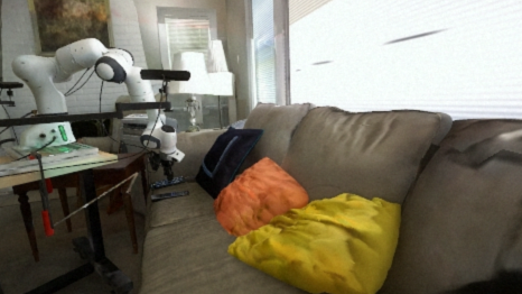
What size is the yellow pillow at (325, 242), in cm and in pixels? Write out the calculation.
Actual span ≈ 35.3 cm
Edges: (249, 232), (394, 252)
Apparent span = √((394 − 249)² + (252 − 232)²) = 146 px
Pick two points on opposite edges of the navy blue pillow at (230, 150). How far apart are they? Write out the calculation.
Actual span ≈ 37.4 cm
Edges: (204, 189), (245, 129)
Apparent span = √((245 − 204)² + (189 − 129)²) = 73 px
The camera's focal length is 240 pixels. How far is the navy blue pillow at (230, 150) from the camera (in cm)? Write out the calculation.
Distance from the camera = focal length × actual span / apparent span = 240 × 37.4 / 73 = 123.0 cm
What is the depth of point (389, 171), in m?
0.612
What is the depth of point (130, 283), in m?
1.135
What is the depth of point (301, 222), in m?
0.645
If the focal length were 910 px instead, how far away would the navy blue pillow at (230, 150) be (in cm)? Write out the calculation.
Distance from the camera = focal length × actual span / apparent span = 910 × 37.4 / 73 = 466.2 cm
